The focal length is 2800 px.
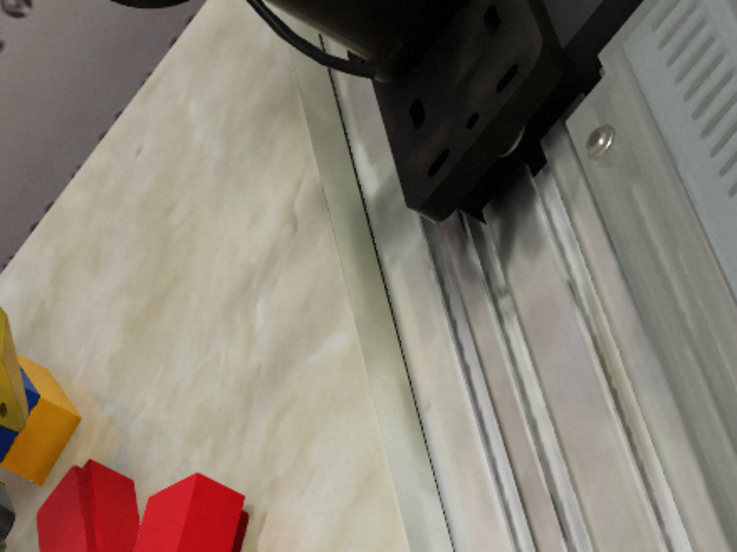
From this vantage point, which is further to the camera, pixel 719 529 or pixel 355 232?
pixel 355 232

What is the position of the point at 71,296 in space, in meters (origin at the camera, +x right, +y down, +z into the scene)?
(-0.124, 0.008, 1.168)

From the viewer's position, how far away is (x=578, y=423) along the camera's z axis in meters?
0.784

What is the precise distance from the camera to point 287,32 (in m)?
0.879

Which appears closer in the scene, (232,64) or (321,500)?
(321,500)

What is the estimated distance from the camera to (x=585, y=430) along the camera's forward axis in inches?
30.68

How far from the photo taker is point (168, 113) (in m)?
1.173

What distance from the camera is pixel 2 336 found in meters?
0.949

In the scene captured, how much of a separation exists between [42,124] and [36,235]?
0.311 feet

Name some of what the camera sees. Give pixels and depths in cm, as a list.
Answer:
- long yellow toy brick (36, 438): 109.0 cm

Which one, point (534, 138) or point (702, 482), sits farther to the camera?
point (534, 138)

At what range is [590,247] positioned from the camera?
825mm

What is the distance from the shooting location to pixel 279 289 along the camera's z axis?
3.260 ft

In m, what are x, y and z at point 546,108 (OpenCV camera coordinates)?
(0.056, -0.053, 0.878)

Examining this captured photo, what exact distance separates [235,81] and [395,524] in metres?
0.329

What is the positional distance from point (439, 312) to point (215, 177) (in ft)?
0.646

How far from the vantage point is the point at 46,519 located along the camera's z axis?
1.008 m

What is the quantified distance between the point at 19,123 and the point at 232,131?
9.57 inches
